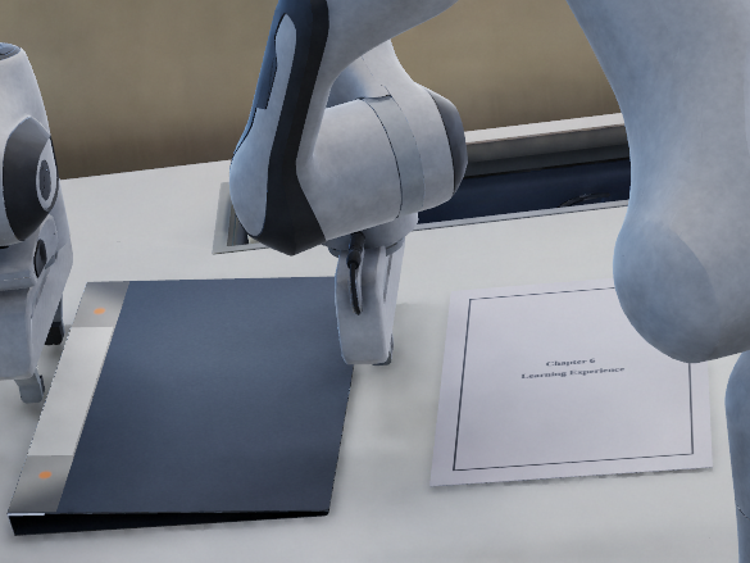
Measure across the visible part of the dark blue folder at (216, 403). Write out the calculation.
Physical span ≈ 24.8 cm
Edges: (42, 408), (347, 401)
Span in the image = sqrt((347 - 42)^2 + (408 - 401)^2) = 305 px
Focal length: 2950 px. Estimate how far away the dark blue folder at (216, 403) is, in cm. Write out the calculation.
Depth = focal length * physical span / span in the image = 2950 * 24.8 / 305 = 239.9 cm
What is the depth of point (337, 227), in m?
2.212
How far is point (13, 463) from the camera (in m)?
2.362
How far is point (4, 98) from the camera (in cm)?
231.5
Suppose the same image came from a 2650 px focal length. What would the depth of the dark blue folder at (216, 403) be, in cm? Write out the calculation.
Depth = focal length * physical span / span in the image = 2650 * 24.8 / 305 = 215.5 cm
